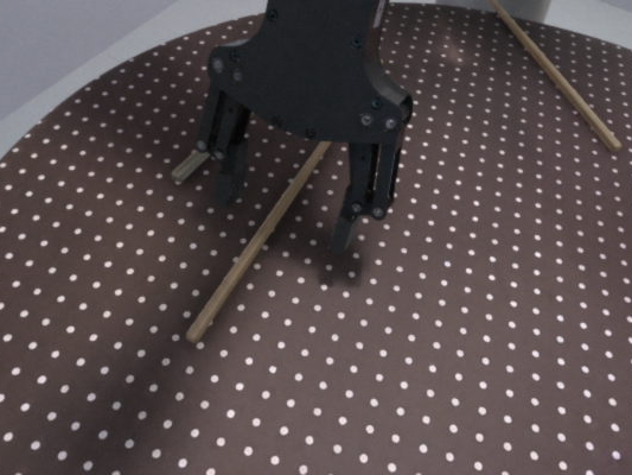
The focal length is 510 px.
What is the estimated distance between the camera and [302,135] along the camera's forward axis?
0.224 metres

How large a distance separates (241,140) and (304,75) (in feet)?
0.181

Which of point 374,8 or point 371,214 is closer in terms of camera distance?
point 374,8

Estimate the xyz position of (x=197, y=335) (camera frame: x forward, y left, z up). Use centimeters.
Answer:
(23.8, 5.5, -4.5)

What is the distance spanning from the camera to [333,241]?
24.7cm

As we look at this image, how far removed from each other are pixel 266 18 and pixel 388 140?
7.0 cm

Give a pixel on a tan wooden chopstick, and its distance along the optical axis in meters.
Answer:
(288, 194), 0.289 meters

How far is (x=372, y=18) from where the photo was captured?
7.71 inches

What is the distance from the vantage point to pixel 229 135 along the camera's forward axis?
24.1 cm

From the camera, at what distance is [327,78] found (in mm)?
208

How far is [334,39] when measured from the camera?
201 millimetres

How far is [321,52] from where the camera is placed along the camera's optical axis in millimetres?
205

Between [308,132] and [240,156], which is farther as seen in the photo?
[240,156]

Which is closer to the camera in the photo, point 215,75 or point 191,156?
point 215,75

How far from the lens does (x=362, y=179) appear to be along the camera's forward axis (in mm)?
227

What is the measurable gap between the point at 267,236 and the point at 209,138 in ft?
0.200

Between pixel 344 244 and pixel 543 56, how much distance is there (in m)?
0.252

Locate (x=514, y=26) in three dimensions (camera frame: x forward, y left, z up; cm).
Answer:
(40.4, -15.8, 16.8)

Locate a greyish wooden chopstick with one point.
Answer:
[193, 158]
